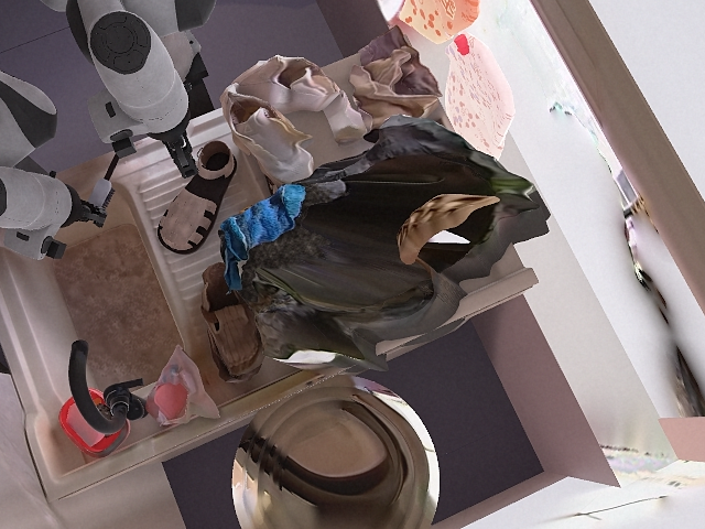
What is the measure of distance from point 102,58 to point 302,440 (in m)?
0.84

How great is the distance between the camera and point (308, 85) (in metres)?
1.40

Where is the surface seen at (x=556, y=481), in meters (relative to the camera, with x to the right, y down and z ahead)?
(0.551, 0.584, 1.932)

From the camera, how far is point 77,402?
1.09 metres

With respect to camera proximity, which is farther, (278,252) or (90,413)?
(278,252)

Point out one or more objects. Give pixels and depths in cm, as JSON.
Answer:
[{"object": "wrapped pink soap", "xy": [173, 385], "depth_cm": 132.4}, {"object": "black tap", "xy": [115, 398], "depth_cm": 128.4}, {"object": "white woven sandal", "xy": [218, 165], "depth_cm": 146.3}, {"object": "crumpled brownish rag", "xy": [378, 109], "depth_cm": 145.6}]

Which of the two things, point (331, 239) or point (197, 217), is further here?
point (197, 217)

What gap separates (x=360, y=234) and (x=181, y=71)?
0.55m

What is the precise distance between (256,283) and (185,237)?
262 mm

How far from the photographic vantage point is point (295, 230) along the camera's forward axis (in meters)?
1.19

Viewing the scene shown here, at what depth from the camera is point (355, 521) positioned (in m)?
1.36

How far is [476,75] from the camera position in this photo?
1513 millimetres

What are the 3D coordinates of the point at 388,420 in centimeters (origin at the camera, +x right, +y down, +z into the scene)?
(6.9, 30.1, 138.4)

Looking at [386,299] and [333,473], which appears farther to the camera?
[333,473]

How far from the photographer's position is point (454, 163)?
131.0 cm

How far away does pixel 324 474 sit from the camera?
1383 mm

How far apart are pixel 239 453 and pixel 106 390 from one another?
0.27 metres

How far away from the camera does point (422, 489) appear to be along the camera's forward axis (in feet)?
4.41
